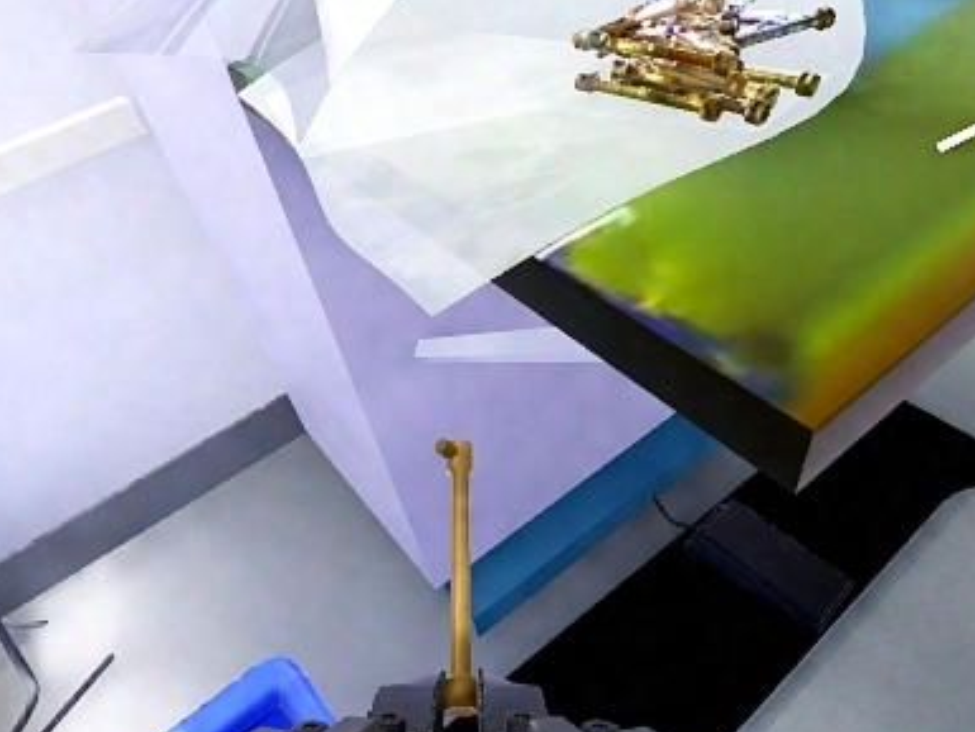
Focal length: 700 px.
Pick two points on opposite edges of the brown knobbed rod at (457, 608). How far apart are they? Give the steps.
Actual size: about 8.1 cm
Opposite edges: (454, 441), (460, 716)
Apparent size = sqrt((460 - 454)^2 + (716 - 441)^2) = 275 px
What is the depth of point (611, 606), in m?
1.053
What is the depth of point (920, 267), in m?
0.243
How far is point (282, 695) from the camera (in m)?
0.378
